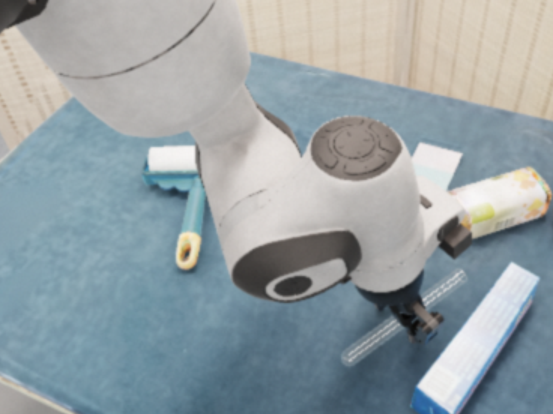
the blue long box @ column 510, row 290 camera depth - 0.72 metres
lens-to-clear glass tube @ column 373, row 339 distance - 0.73 metres
camera range to the point at column 191, row 74 - 0.32 metres
camera distance the point at column 125, row 176 minus the point at column 111, row 389 - 0.24 metres
measured depth of the point at column 45, row 372 - 0.77 metres
direct distance the point at column 111, row 389–the clear glass tube @ column 373, row 339 - 0.32 metres
depth at the point at column 50, row 290 - 0.85 metres
sensor-to-point at column 6, row 101 distance - 1.37 metres
